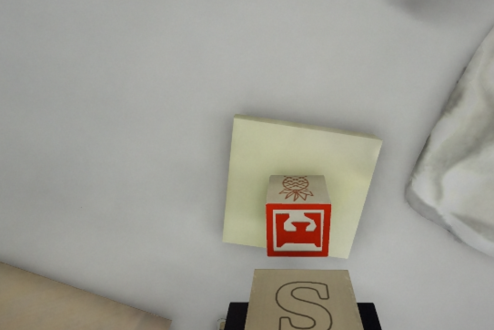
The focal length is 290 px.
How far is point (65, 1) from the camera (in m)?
0.136
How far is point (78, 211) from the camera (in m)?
0.181
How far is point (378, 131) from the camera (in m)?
0.160
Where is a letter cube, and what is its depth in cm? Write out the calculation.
Pixel: (287, 230)
Opposite edges: (298, 175), (298, 256)
Apparent span = 256 − 175 = 81 px
Physical span ≈ 4.1 cm
Distance = focal length × physical span / apparent span = 290 × 4.1 / 81 = 14.7 cm
